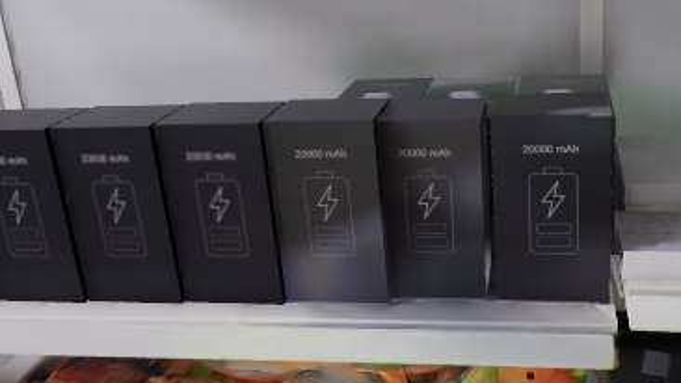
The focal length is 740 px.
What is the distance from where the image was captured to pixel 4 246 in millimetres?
752

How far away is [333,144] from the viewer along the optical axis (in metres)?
0.63

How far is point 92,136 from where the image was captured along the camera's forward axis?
26.93 inches

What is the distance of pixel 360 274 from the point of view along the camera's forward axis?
674 mm

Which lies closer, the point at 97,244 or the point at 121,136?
the point at 121,136

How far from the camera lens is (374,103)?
664 millimetres

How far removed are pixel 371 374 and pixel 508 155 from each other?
42.7 centimetres

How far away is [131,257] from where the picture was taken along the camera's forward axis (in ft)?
2.37

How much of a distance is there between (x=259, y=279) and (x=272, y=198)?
0.08 metres

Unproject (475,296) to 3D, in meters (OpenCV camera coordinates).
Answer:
(0.123, 0.095, 0.667)

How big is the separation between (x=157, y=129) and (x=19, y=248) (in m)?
0.20

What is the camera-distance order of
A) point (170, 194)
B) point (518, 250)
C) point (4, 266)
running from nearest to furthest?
point (518, 250) < point (170, 194) < point (4, 266)

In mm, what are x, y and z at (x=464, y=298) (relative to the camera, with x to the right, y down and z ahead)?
(113, 97, 670)

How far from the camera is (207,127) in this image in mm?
654

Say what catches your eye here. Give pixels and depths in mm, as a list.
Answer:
- upright black box (572, 216): 612 mm

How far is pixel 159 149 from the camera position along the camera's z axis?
26.58 inches

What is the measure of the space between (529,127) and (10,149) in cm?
46.8

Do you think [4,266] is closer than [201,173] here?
No
